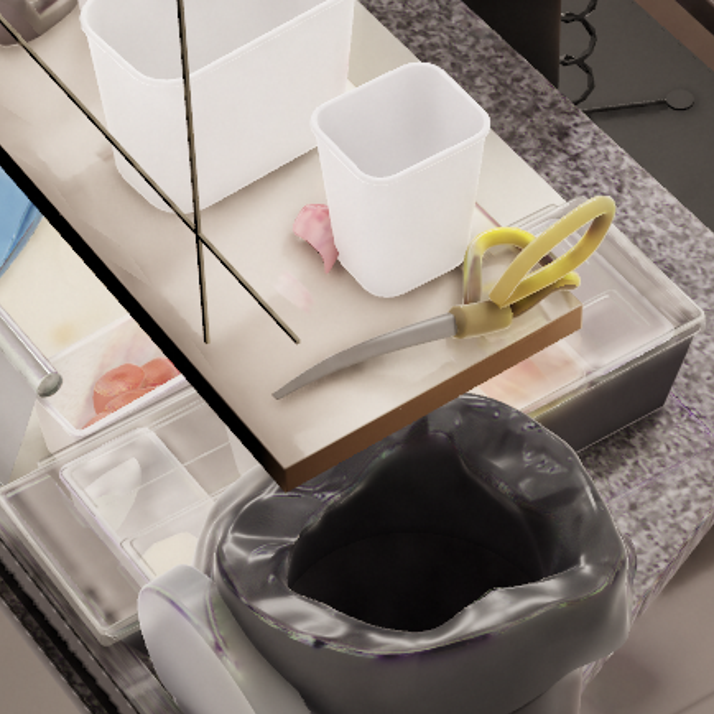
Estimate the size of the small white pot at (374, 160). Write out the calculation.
Physical span: about 11.6 cm
Edges: (389, 71), (432, 279)
Apparent span = sqrt((432 - 389)^2 + (279 - 71)^2) = 212 px
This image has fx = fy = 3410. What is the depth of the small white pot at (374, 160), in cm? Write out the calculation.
Depth = focal length * physical span / apparent span = 3410 * 11.6 / 212 = 186.6 cm
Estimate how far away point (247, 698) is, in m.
2.069
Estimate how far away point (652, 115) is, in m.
3.413
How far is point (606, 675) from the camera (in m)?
3.456
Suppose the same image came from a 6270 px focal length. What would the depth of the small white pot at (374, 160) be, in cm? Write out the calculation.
Depth = focal length * physical span / apparent span = 6270 * 11.6 / 212 = 343.1 cm
